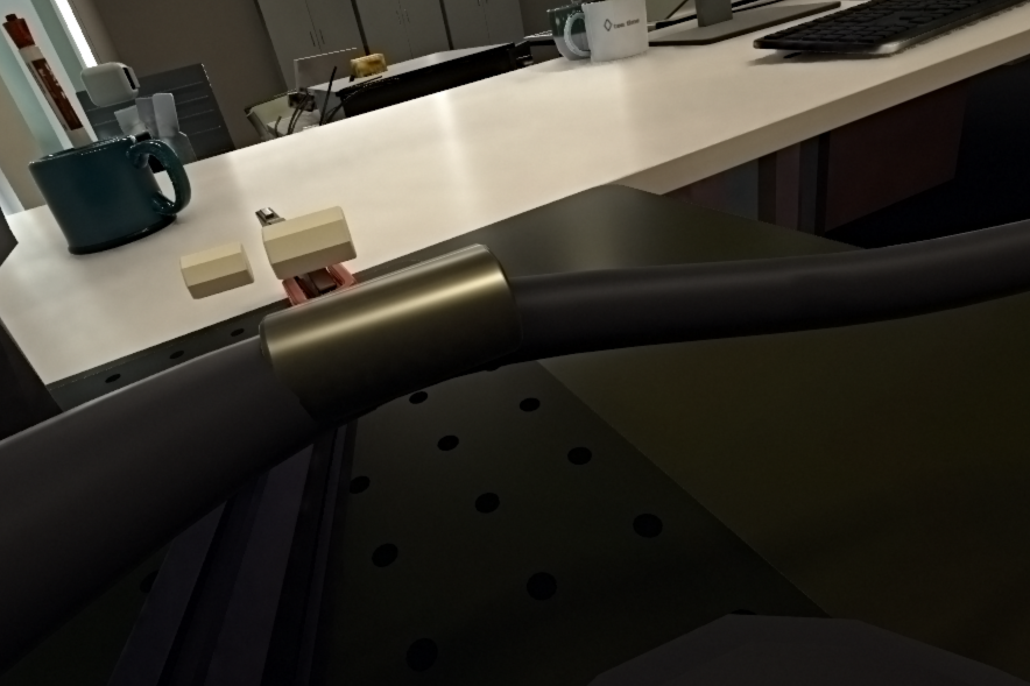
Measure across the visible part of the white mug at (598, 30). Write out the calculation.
Real span ~ 13.4 cm
Edge pixels: (564, 37), (646, 21)
Span in the image = sqrt((646 - 564)**2 + (37 - 21)**2) = 84 px
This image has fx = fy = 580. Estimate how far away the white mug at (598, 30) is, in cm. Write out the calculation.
Depth = focal length * real span / span in the image = 580 * 13.4 / 84 = 92.5 cm
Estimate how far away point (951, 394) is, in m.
0.150
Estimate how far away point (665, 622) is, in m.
0.101
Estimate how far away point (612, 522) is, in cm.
12.2
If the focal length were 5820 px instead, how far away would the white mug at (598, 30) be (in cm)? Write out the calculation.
Depth = focal length * real span / span in the image = 5820 * 13.4 / 84 = 928.4 cm
